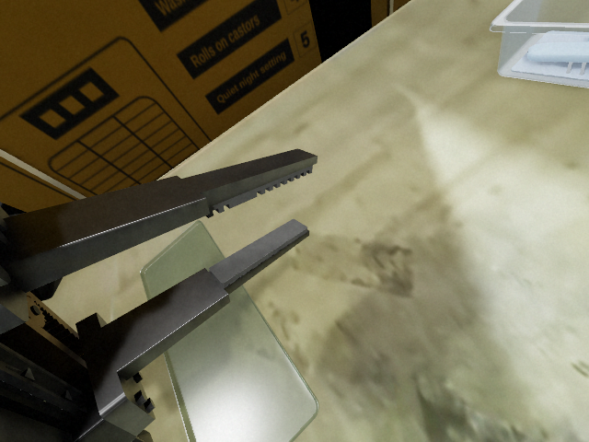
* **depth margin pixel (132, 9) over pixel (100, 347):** 262 mm
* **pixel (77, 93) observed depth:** 364 mm
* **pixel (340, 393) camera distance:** 186 mm
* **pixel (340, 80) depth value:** 410 mm
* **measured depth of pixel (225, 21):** 396 mm
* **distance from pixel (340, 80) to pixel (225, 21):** 232 mm
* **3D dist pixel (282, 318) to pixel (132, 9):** 495 mm
